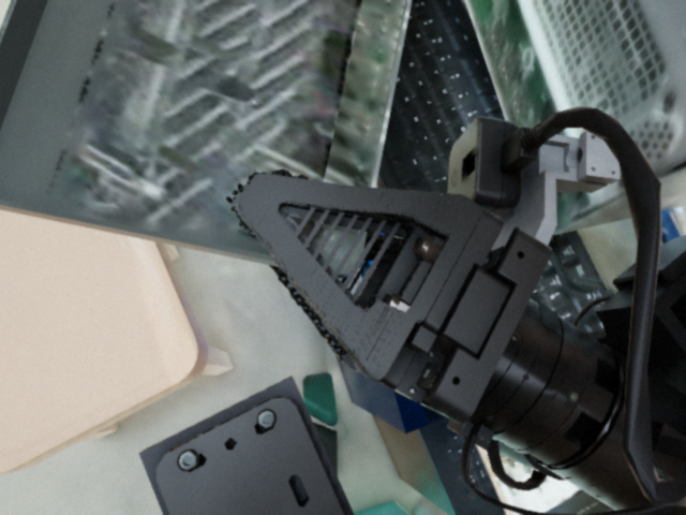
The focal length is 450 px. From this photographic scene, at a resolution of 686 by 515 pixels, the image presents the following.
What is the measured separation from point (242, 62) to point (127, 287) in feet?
1.44

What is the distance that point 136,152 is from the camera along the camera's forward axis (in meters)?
0.20

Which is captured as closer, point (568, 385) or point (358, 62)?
point (568, 385)

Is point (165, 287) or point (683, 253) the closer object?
point (683, 253)

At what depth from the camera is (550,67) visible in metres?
0.26

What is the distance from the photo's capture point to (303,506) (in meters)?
0.22

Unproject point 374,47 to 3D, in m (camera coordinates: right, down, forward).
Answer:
(0.014, -0.093, 0.200)

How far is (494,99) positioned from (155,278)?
1.455 ft

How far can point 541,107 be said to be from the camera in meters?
0.28

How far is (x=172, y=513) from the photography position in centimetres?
20.8

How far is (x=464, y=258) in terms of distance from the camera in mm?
144

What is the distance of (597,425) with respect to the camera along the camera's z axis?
0.17m

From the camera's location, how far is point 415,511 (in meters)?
0.98

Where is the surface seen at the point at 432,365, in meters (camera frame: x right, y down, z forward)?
(0.031, 0.037, 0.153)

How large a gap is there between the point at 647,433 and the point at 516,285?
2.20 inches

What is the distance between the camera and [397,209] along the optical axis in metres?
0.15

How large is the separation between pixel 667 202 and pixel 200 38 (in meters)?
0.30

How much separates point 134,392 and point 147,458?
36.5 cm

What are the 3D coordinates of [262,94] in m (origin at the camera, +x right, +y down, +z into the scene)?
(-0.036, -0.074, 0.206)

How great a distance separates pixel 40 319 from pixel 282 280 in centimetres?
47.2

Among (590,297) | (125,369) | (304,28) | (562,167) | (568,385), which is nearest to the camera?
(568,385)

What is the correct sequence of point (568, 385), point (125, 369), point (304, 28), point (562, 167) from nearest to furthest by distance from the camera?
point (568, 385)
point (562, 167)
point (304, 28)
point (125, 369)

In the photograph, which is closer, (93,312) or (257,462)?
(257,462)
